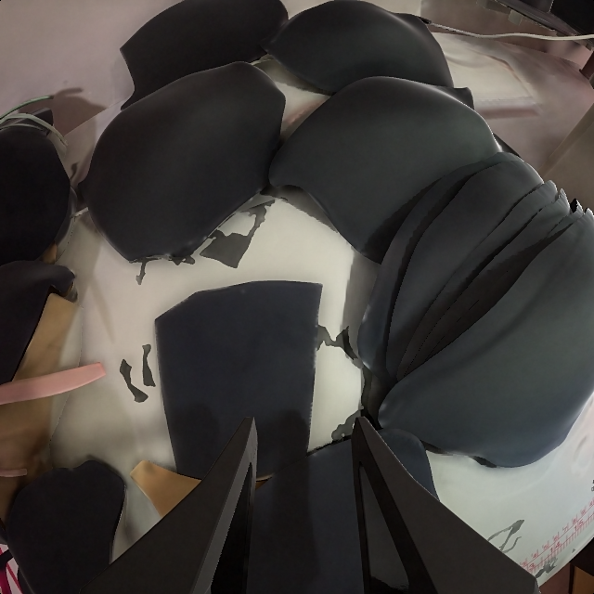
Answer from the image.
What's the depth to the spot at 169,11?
5.6 inches
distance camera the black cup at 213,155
5.2 inches
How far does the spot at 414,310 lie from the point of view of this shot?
4.5 inches
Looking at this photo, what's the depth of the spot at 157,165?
5.1 inches
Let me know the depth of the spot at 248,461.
3.0 inches
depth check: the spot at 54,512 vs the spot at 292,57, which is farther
The spot at 292,57
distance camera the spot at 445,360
3.7 inches
